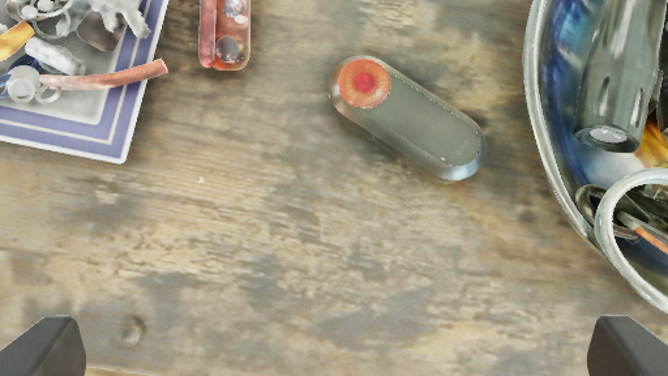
Q1. how far forward must the claw go to be level with the copper-pink strap at x=128, y=76
Give it in mm.
A1. Approximately 239 mm

Q2. Is my end effector aligned on point x=346, y=106 inside 35 mm? (yes/no)
A2. No

Q3. Would the hand remain short of point x=346, y=106 following a 120 mm forward move along its axis? (yes/no)
A3. Yes

Q4. I need to point straight at point x=118, y=350. How much left/right, how much up/down? Give it in mm.
A4. Left 111 mm and down 172 mm

Q5. right of the claw: the copper-pink strap at x=128, y=76? (yes/no)
A5. No

Q6. Horizontal alignment with point x=120, y=81 requires moving which way, left or right?
A6. Left

Q7. What forward distance along the gripper's axis separates the fingertips from point x=120, y=81? Give it in mm.
A7. Approximately 241 mm

